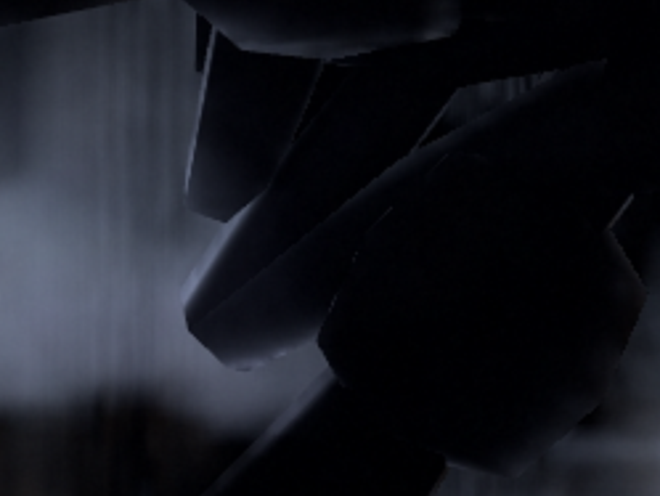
Judging by eye, the spot at pixel (96, 171) is 3.2 centimeters from the camera.
Measured from the camera, the spot at pixel (446, 197) is 2.5 centimeters away.
The spot at pixel (9, 253) has a depth from the camera of 3.0 centimeters.
